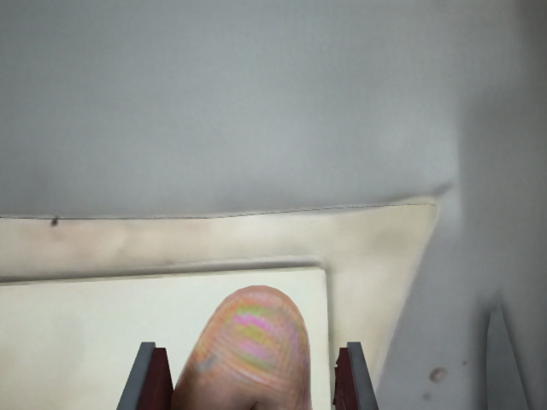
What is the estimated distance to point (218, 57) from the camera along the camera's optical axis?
0.818ft

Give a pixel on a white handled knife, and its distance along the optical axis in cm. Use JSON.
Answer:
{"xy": [508, 385], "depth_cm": 25.1}

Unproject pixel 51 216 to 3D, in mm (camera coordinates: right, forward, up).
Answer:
(-124, 256, -6)

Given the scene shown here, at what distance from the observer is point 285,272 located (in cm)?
24.8

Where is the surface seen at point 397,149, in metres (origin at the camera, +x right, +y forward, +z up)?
(0.068, 0.253, 0.030)

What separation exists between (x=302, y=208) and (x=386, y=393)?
11.7 cm

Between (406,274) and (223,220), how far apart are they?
106 mm

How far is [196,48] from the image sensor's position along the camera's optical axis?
0.817 ft

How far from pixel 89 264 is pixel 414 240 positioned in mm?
182

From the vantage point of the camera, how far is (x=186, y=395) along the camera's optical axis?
4.70 inches

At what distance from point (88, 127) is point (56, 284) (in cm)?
8.7

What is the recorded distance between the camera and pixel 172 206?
255 millimetres

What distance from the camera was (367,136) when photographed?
253mm

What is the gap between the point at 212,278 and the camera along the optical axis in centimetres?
24.8

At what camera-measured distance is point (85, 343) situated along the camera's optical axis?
0.250 m
